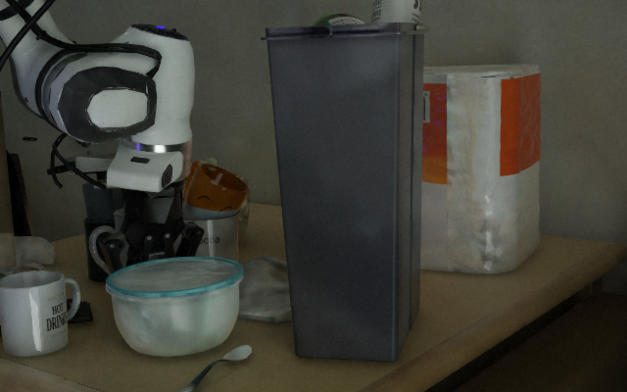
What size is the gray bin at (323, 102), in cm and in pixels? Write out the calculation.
True size: about 35.4 cm
Edges: (344, 24), (344, 359)
Size in pixels = 359 - 24 = 335 px
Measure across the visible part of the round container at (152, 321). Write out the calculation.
True size: about 13.7 cm
Edges: (115, 322), (237, 313)
Size in pixels = sqrt((237 - 115)^2 + (322 - 313)^2) = 122 px
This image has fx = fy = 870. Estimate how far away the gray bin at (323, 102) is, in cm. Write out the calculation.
Depth = focal length * true size / size in pixels = 870 * 35.4 / 335 = 91.9 cm
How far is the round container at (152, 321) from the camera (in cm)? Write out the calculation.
Depth = focal length * true size / size in pixels = 870 * 13.7 / 122 = 97.7 cm
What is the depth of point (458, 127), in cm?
123.3
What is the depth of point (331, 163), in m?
0.894
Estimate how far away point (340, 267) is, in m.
0.916
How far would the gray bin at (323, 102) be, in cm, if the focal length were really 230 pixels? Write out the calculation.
Depth = focal length * true size / size in pixels = 230 * 35.4 / 335 = 24.3 cm
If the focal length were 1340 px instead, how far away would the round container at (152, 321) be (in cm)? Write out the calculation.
Depth = focal length * true size / size in pixels = 1340 * 13.7 / 122 = 150.5 cm
